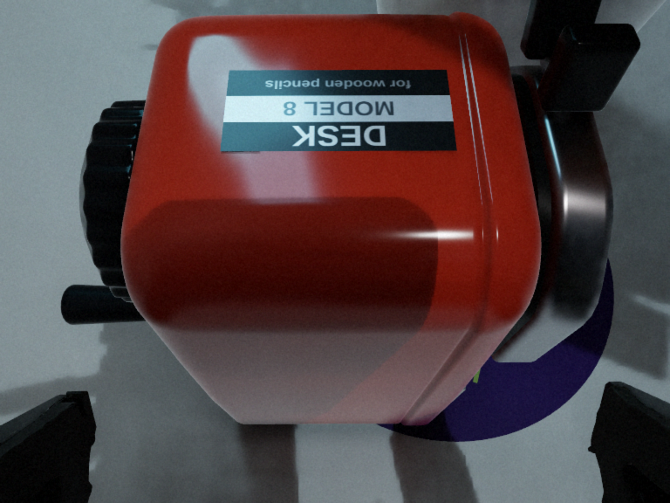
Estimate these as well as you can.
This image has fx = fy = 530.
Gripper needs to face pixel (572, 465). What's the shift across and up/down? Right 74 millimetres, down 67 millimetres
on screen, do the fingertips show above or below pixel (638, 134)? Below
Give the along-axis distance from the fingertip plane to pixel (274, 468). 45 millimetres
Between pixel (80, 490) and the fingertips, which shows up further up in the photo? The fingertips
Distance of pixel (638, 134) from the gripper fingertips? 197 millimetres
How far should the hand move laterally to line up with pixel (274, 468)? Left 20 millimetres
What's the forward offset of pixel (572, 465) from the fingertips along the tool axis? 46 millimetres
